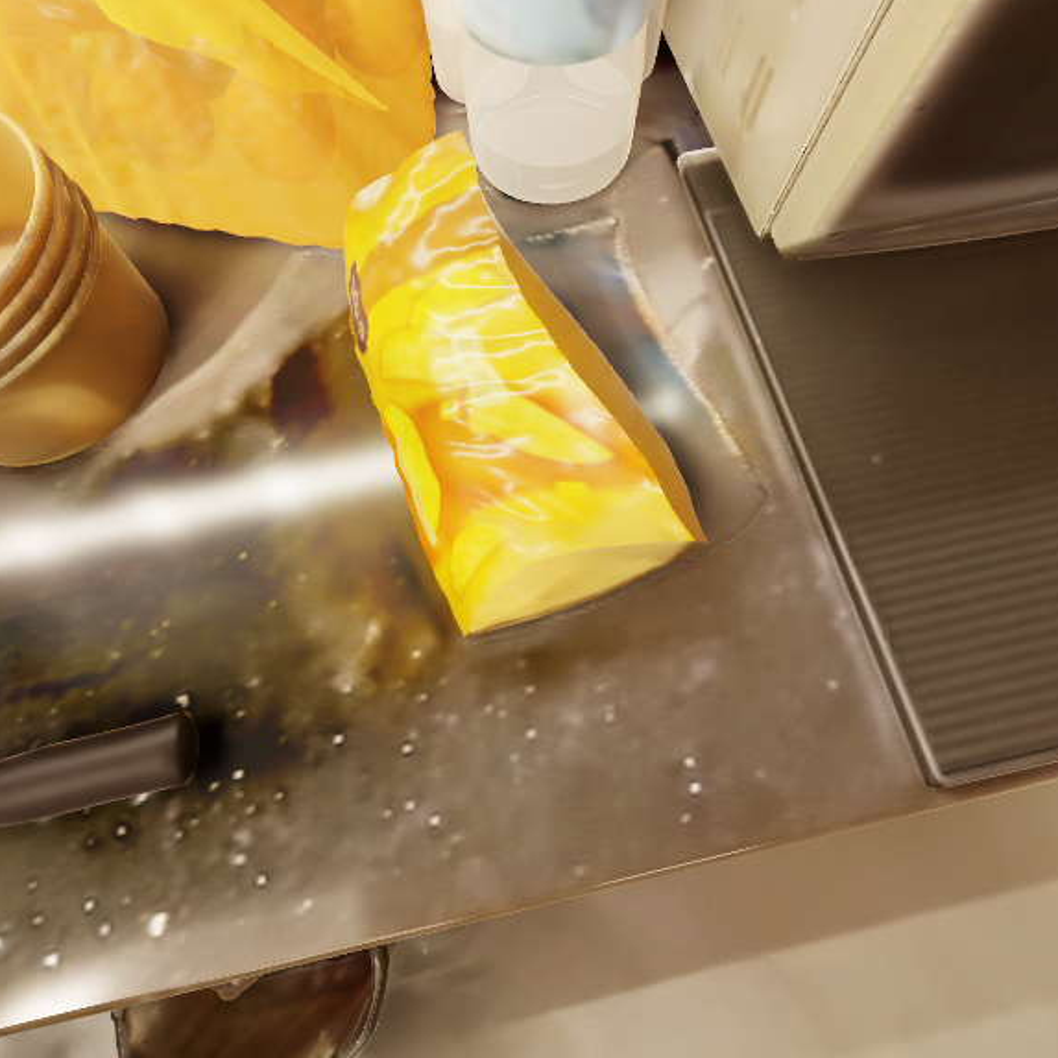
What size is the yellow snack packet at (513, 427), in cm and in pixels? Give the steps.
True span ≈ 19.0 cm
Endpoints: (395, 171), (592, 598)
Span in pixels = √((592 − 395)² + (598 − 171)²) = 470 px
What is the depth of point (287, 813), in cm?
20.5
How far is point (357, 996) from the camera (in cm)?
59.8
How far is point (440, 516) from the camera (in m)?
0.210
